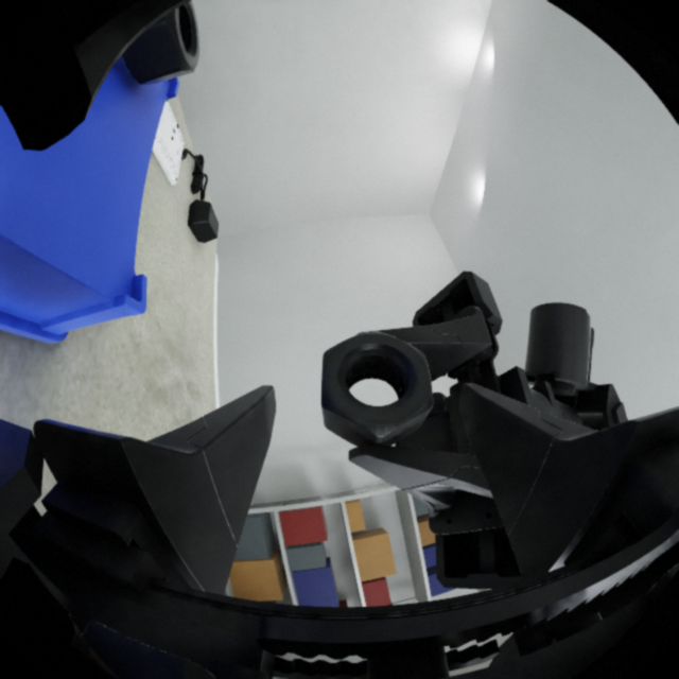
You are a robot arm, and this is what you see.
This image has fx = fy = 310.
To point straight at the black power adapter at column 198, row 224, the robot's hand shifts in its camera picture up.
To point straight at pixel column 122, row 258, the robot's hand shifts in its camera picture up.
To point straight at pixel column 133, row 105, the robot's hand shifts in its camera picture up.
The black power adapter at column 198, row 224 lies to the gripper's left.
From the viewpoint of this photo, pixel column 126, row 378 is 7 in away.
